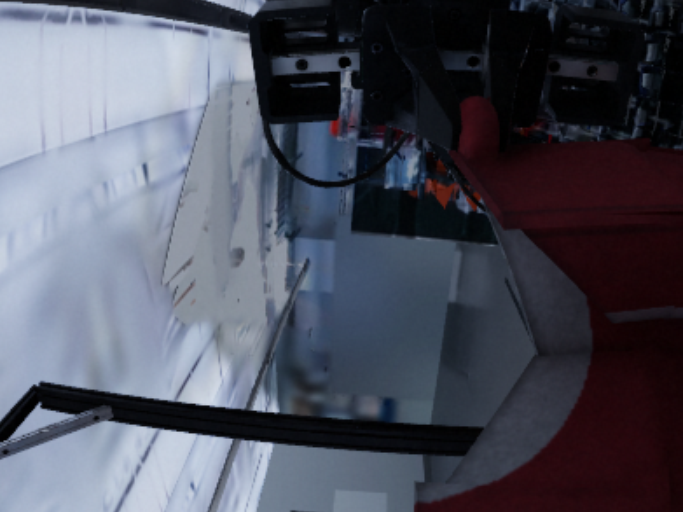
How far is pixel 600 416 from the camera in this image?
155 mm

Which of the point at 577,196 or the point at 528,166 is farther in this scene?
the point at 528,166

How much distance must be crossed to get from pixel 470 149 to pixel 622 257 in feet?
0.198

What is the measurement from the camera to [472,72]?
0.238m

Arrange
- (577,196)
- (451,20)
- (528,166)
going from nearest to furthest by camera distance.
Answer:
1. (577,196)
2. (528,166)
3. (451,20)

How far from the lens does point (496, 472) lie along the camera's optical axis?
0.145 m

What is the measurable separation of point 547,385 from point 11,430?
736 mm

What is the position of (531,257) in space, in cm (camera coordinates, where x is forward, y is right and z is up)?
(19.3, 7.5, 0.0)

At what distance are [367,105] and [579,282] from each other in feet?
0.440

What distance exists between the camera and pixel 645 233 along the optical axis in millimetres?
109

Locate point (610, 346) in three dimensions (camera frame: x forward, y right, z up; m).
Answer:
(0.188, 0.111, -0.036)

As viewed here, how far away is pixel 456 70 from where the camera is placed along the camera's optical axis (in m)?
0.238

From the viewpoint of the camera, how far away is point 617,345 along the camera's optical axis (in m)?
0.187

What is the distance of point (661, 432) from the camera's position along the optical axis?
0.140m

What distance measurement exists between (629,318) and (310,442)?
22.25 inches

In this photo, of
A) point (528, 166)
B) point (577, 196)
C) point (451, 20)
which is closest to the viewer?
point (577, 196)

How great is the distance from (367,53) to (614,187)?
132mm

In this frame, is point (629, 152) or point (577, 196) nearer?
point (577, 196)

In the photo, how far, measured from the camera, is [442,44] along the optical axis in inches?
9.02

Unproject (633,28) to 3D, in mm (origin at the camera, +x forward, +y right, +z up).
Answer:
(200, 132, 113)

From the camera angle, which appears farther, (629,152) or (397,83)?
(397,83)

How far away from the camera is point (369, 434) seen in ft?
2.124

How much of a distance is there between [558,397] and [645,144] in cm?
10.5
